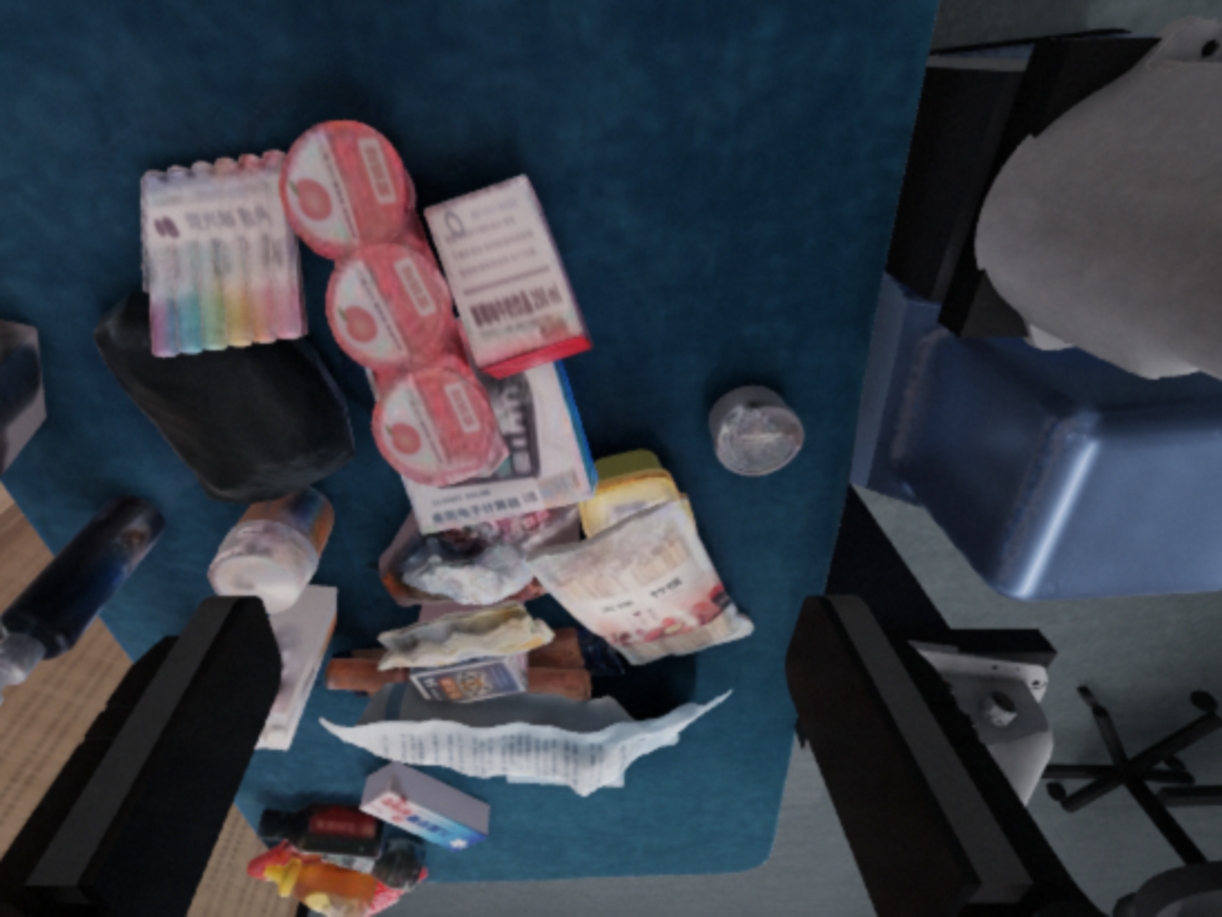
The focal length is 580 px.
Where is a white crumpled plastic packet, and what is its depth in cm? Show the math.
Position in the image: (485, 587)
Edges: (421, 589), (526, 564)
Apparent size = sqrt((526 - 421)**2 + (589 - 564)**2) = 108 px
True size ~ 8.9 cm
Distance = focal length * true size / apparent size = 580 * 8.9 / 108 = 47.8 cm
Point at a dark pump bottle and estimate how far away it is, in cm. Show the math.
Position in the image: (50, 599)
Edges: (58, 554), (108, 602)
Apparent size = sqrt((108 - 58)**2 + (602 - 554)**2) = 69 px
True size ~ 5.1 cm
Distance = focal length * true size / apparent size = 580 * 5.1 / 69 = 42.9 cm
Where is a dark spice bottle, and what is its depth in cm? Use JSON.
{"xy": [398, 853], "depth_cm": 77.5}
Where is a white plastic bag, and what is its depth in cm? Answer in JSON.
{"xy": [507, 724], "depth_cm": 51.3}
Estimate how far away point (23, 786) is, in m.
1.041
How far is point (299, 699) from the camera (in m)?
0.479
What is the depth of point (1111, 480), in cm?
43.4
